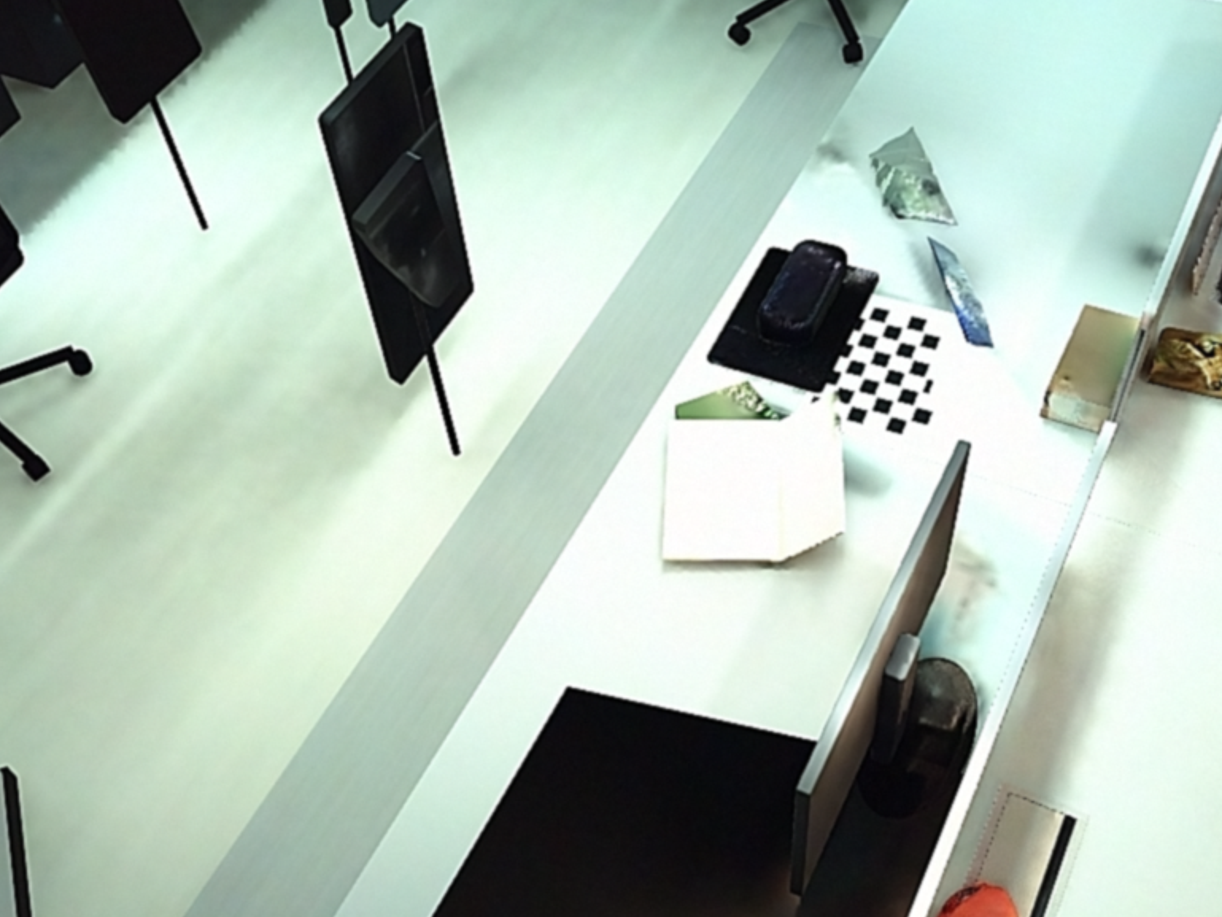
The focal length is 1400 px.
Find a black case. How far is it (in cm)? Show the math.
Position in the image: (825, 270)
Endpoints: (775, 278), (829, 307)
Size in the image = √((829 - 775)² + (307 - 278)²) = 61 px
Physical size ≈ 10.8 cm
Depth = focal length · physical size / size in the image = 1400 · 10.8 / 61 = 247.9 cm
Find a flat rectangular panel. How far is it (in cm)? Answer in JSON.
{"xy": [1016, 871], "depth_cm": 186.4}
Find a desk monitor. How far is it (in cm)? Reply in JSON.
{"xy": [903, 720], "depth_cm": 193.3}
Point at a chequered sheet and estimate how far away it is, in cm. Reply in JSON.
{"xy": [903, 385], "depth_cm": 238.6}
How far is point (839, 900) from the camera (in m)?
1.86
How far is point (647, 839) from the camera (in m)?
1.94
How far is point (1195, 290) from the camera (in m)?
2.44
